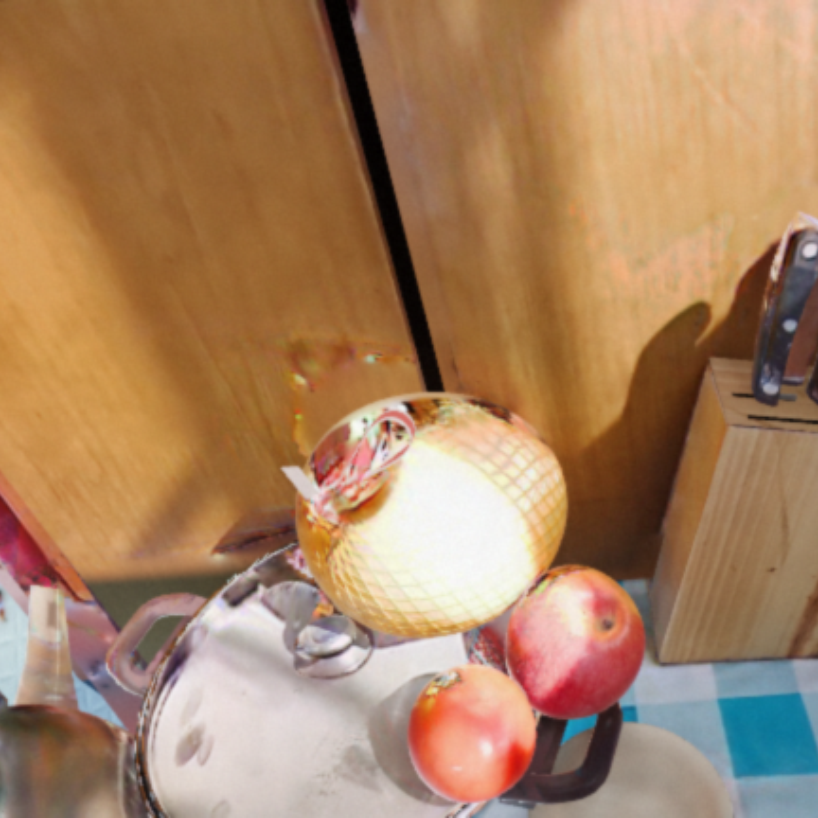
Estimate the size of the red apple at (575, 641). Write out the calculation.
True size ≈ 8.5 cm
Edge pixels: (575, 564), (575, 719)
Size in pixels = 719 - 564 = 155 px
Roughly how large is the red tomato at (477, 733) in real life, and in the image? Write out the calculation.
True size ≈ 6.7 cm
Edge pixels: (407, 733), (535, 733)
Size in pixels = 535 - 407 = 128 px
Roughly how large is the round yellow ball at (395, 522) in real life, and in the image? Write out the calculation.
True size ≈ 15.9 cm
Edge pixels: (299, 546), (564, 480)
Size in pixels = √((564 - 299)² + (546 - 480)²) = 273 px
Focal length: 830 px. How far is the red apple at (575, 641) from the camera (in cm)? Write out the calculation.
Distance from the camera = focal length · true size / size in pixels = 830 · 8.5 / 155 = 45.5 cm
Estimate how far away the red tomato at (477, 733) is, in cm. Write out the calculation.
Distance from the camera = focal length · true size / size in pixels = 830 · 6.7 / 128 = 43.4 cm
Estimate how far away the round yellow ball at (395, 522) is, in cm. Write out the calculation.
Distance from the camera = focal length · true size / size in pixels = 830 · 15.9 / 273 = 48.3 cm
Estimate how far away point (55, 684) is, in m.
0.56
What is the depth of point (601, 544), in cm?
62.6
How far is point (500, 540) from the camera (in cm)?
45.3
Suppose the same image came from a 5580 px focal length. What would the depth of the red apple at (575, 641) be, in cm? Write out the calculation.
Distance from the camera = focal length · true size / size in pixels = 5580 · 8.5 / 155 = 306.0 cm
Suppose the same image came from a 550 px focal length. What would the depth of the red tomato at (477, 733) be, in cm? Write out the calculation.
Distance from the camera = focal length · true size / size in pixels = 550 · 6.7 / 128 = 28.8 cm
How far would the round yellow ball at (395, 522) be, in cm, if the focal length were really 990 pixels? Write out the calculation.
Distance from the camera = focal length · true size / size in pixels = 990 · 15.9 / 273 = 57.7 cm
